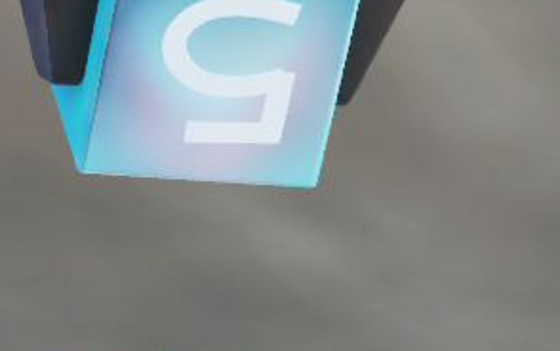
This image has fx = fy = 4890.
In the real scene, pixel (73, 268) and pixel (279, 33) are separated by 9.3 cm, point to point.
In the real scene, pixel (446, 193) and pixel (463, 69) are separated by 4.5 cm, point to point.
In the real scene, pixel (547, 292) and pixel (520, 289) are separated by 0.4 cm, point to point.
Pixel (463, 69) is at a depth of 74.5 cm.
